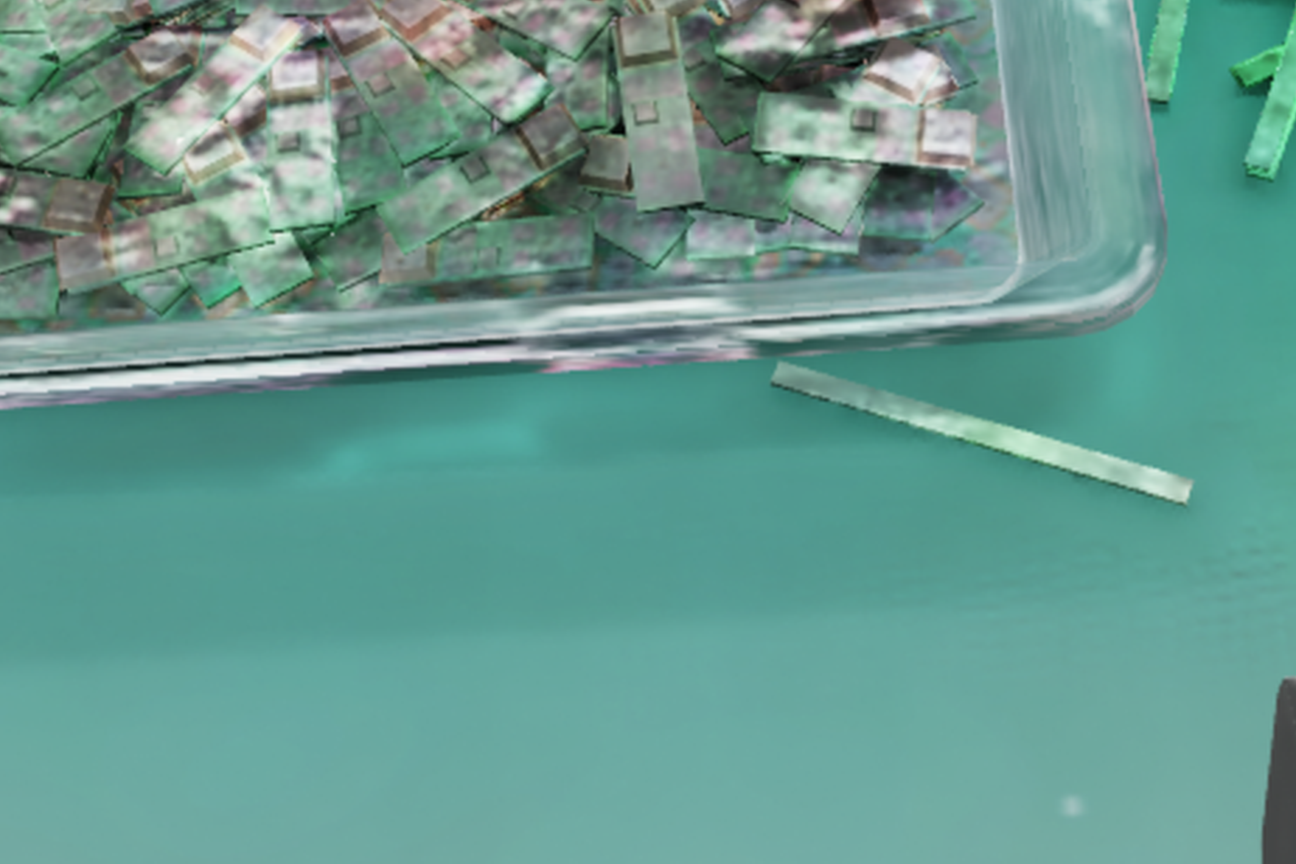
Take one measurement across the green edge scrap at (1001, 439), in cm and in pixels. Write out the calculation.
Real size ≈ 6.2 cm
Edges: (774, 373), (1188, 493)
Size in the image = √((1188 − 774)² + (493 − 373)²) = 431 px
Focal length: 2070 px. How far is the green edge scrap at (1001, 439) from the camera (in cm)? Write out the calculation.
Depth = focal length × real size / size in the image = 2070 × 6.2 / 431 = 29.8 cm
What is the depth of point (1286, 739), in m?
0.13
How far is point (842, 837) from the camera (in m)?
0.27
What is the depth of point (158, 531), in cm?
30.5
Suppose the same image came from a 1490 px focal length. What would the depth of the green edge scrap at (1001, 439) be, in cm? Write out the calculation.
Depth = focal length × real size / size in the image = 1490 × 6.2 / 431 = 21.4 cm
